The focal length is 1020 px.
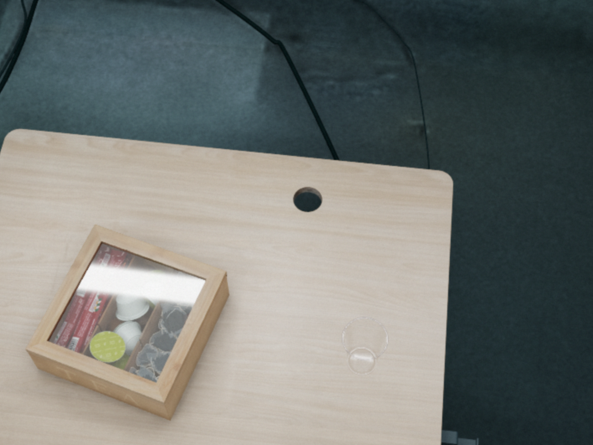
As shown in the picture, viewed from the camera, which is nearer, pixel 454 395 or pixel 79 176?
pixel 79 176

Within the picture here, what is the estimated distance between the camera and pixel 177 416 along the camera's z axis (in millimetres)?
1561

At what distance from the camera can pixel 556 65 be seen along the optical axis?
8.925 feet

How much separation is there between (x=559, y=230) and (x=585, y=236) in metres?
0.061

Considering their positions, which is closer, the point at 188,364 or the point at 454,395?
the point at 188,364

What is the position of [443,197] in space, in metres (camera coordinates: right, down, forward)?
(0.253, -0.043, 1.750)

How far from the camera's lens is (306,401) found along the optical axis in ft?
5.160

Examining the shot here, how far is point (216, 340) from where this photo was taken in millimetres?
1622

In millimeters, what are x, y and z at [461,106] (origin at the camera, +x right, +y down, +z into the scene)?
(429, -301, 2656)

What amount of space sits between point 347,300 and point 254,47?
4.154 ft

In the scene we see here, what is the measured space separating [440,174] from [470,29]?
3.689 ft

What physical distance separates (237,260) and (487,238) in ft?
3.142

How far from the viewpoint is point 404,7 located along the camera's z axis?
2819 millimetres

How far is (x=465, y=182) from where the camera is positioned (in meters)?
2.544

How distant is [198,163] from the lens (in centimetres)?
178.4

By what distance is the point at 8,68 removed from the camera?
2704 mm

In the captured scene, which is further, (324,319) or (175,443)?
(324,319)
